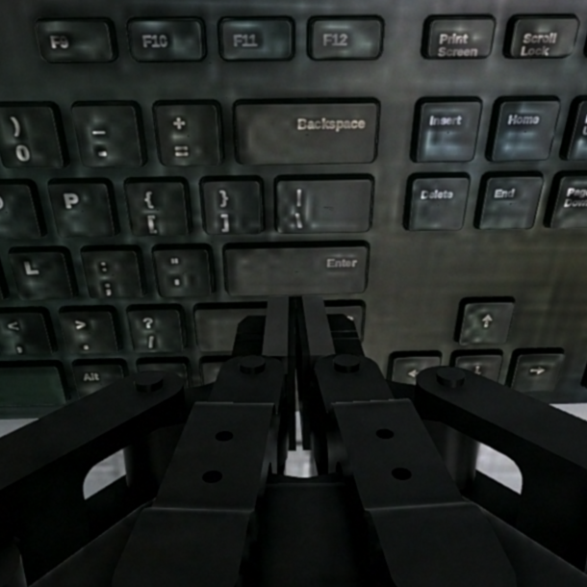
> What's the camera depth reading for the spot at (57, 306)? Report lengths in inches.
6.9
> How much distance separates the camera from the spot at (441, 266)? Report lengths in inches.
6.9
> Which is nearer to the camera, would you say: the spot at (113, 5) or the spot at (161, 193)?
spot at (113, 5)
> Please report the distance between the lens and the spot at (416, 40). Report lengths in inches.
5.6
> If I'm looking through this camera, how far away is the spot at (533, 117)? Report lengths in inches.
5.9
